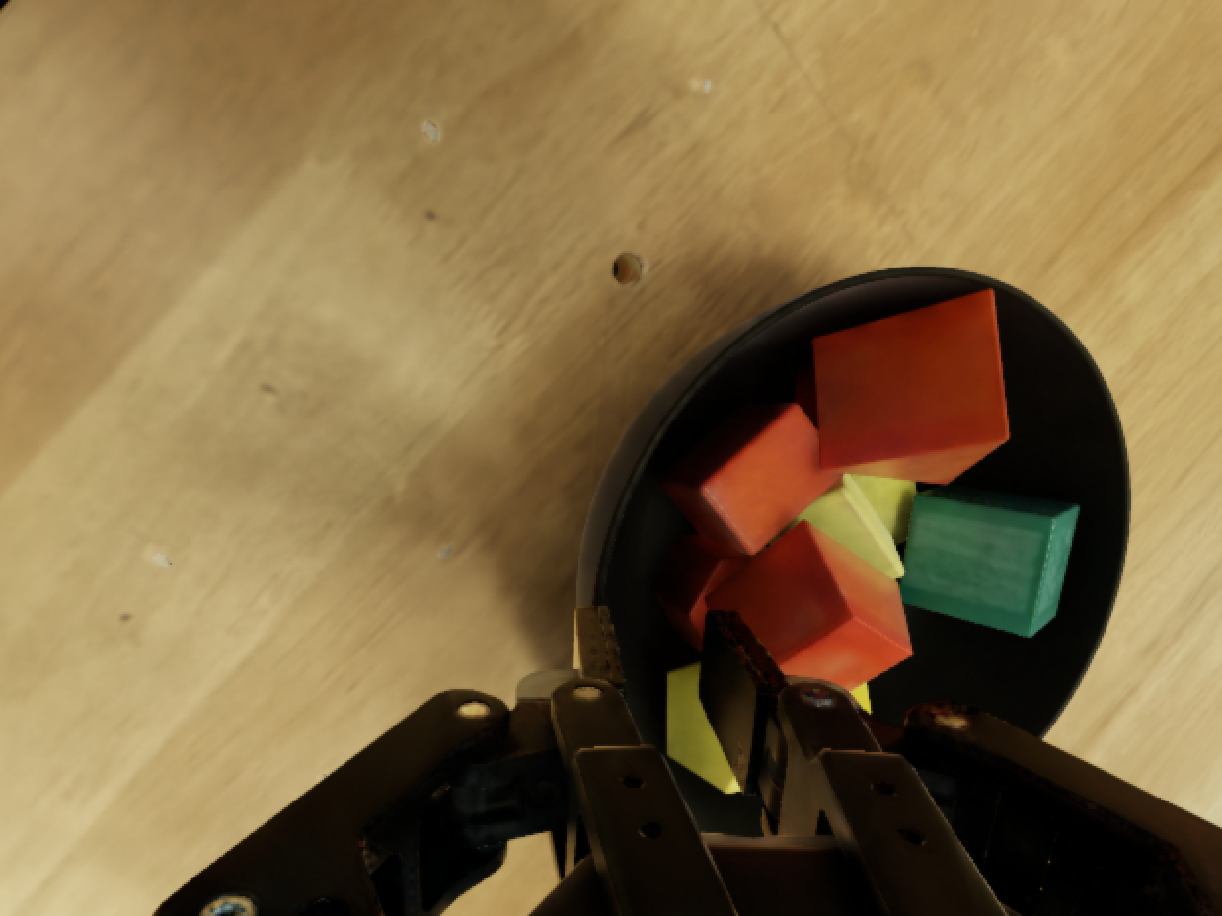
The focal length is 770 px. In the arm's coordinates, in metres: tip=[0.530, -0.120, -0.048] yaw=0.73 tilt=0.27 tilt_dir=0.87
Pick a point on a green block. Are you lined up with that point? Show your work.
Green block: at (978, 557)
Spot straight below the gripper: (588, 590)
Error right in the picture ≈ 0.125 m
Error up in the picture ≈ 0.003 m
Picture right, in the arm's axes = (cos(yaw), sin(yaw)) = (cos(0.73), sin(0.73)) = (0.745, 0.667)
Picture up, in the arm's axes = (-sin(yaw), cos(yaw)) = (-0.667, 0.745)
Move = error right × picture right + error up × picture up = 0.125 × (0.745, 0.667) + 0.003 × (-0.667, 0.745) = (0.091, 0.086) m
New position = tip + move = (0.530, -0.120) + (0.091, 0.086) = (0.621, -0.034) m
Distance to move = √(0.091² + 0.086²) = 0.125 m
Lined up (within 0.02 m)? 0.125 ≥ 0.02, so no
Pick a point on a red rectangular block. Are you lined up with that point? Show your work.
Red rectangular block: at (759, 468)
Spot straight below the gripper: (588, 590)
Error right in the picture ≈ 0.051 m
Error up in the picture ≈ 0.031 m
Picture right, in the arm's axes = (cos(yaw), sin(yaw)) = (cos(0.73), sin(0.73)) = (0.745, 0.667)
Picture up, in the arm's axes = (-sin(yaw), cos(yaw)) = (-0.667, 0.745)
Move = error right × picture right + error up × picture up = 0.051 × (0.745, 0.667) + 0.031 × (-0.667, 0.745) = (0.017, 0.057) m
New position = tip + move = (0.530, -0.120) + (0.017, 0.057) = (0.547, -0.063) m
Distance to move = √(0.017² + 0.057²) = 0.059 m
Lined up (within 0.02 m)? 0.059 ≥ 0.02, so no
